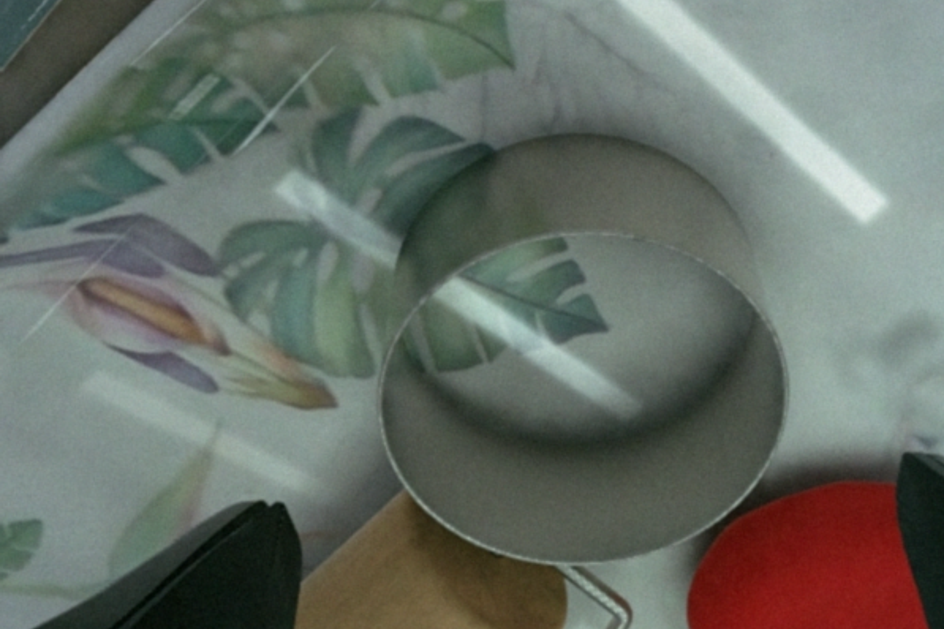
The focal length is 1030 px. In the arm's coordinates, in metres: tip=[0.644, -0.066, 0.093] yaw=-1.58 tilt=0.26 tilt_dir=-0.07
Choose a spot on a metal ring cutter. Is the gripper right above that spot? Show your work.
Metal ring cutter: at (516, 187)
Going straight down, the gripper lands at: (581, 262)
Offset right in the picture ≈ -0.009 m
Offset up in the picture ≈ 0.024 m
Picture right, in the arm's axes = (cos(yaw), sin(yaw)) = (cos(-1.58), sin(-1.58)) = (-0.009, -1.000)
Picture up, in the arm's axes = (-sin(yaw), cos(yaw)) = (1.000, -0.009)
Move = offset right · picture right + offset up · picture up = -0.009 · (-0.009, -1.000) + 0.024 · (1.000, -0.009) = (0.024, 0.009) m
Goal = tip + move = (0.644, -0.066) + (0.024, 0.009) = (0.668, -0.057) m
Distance to move = √(0.024² + 0.009²) = 0.026 m
Lined up (within 0.02 m)? 0.026 ≥ 0.02, so no
